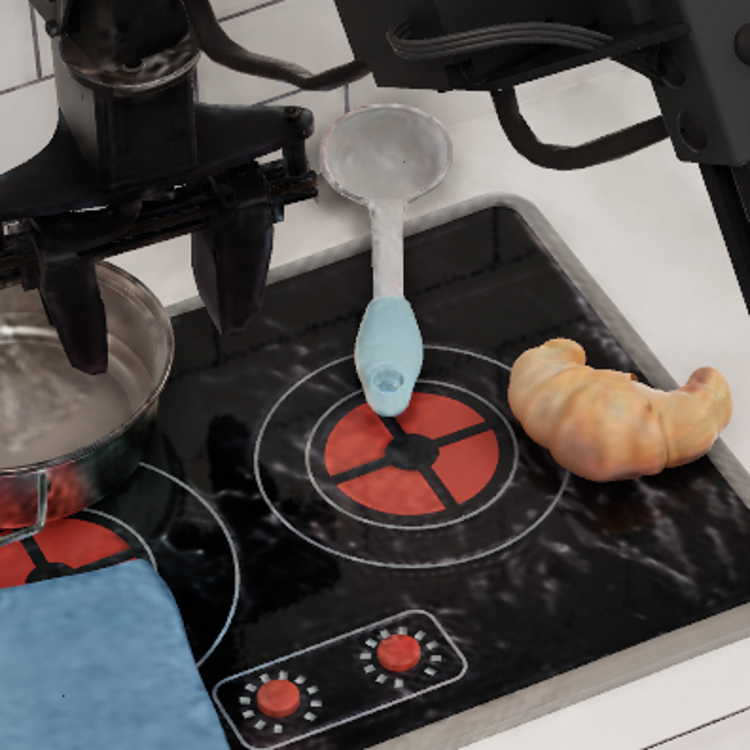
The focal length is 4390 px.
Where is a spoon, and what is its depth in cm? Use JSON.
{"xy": [406, 141], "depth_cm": 137.2}
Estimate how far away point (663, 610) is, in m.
1.223
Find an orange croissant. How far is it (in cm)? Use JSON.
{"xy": [629, 430], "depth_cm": 124.8}
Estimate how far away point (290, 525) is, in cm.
125.9
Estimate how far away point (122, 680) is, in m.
1.210
